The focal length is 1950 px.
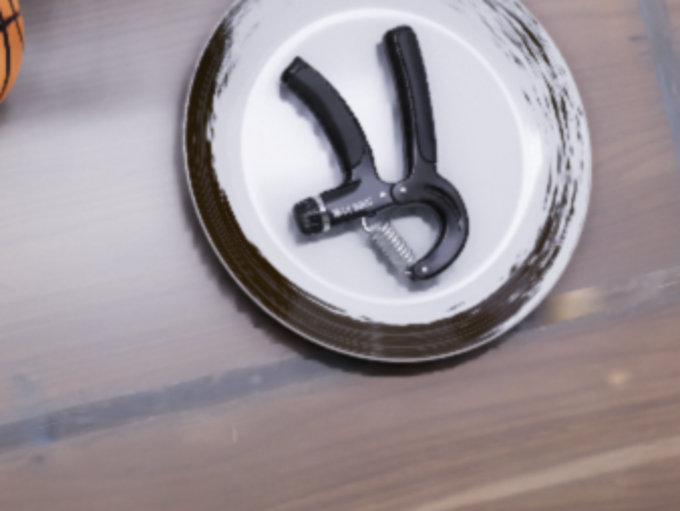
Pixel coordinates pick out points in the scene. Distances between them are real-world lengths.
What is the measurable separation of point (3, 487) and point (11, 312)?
0.100 meters

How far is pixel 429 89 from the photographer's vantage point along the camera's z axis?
3.981 feet

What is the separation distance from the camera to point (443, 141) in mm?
1209

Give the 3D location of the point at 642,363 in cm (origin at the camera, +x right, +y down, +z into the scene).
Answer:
(18.9, 6.7, 121.9)

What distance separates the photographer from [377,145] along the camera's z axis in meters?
1.196

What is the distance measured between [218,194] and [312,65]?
10.5cm

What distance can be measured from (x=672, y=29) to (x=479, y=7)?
137 millimetres

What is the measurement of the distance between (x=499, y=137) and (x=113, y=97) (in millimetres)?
242

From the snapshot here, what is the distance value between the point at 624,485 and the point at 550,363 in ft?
0.289

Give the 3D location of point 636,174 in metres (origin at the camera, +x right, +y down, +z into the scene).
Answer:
(0.189, -0.052, 1.244)

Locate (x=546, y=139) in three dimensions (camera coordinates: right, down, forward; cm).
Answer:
(12.9, -7.2, 122.4)

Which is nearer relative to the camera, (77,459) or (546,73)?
(77,459)

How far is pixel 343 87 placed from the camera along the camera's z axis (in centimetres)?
119.8

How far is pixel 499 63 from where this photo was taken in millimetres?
1229

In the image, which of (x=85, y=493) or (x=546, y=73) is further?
(x=546, y=73)

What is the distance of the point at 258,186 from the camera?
46.09 inches

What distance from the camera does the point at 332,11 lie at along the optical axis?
47.46 inches

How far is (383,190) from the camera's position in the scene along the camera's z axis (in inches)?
46.09

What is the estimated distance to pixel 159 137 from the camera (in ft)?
3.819

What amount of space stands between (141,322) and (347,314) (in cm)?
12.3
